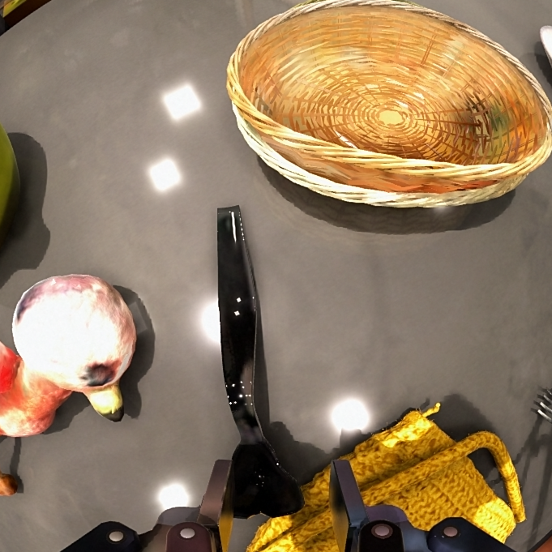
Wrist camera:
depth order the wicker basket at (346,113) vs the animal toy at (73,322) - farther ... the wicker basket
which nearer point (372,124) or the black utensil at (263,472) ... the black utensil at (263,472)
depth at point (355,521) ... 7.2cm
